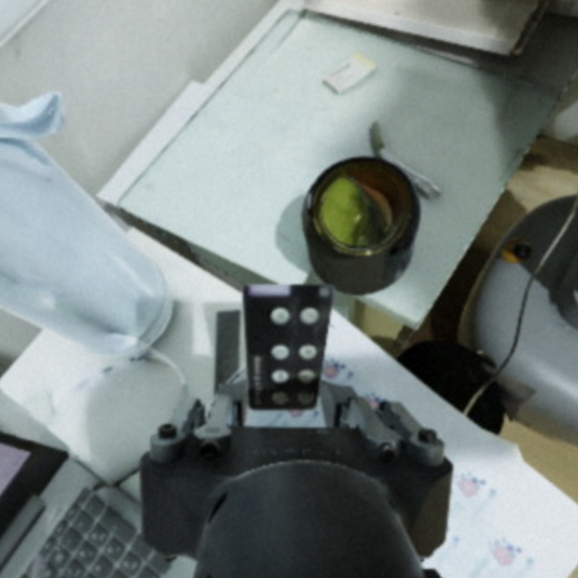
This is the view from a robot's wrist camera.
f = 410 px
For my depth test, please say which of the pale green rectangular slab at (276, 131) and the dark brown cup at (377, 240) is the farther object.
The pale green rectangular slab

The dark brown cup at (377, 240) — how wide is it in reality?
0.096 m

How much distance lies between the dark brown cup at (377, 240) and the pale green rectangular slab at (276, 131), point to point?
0.263 m

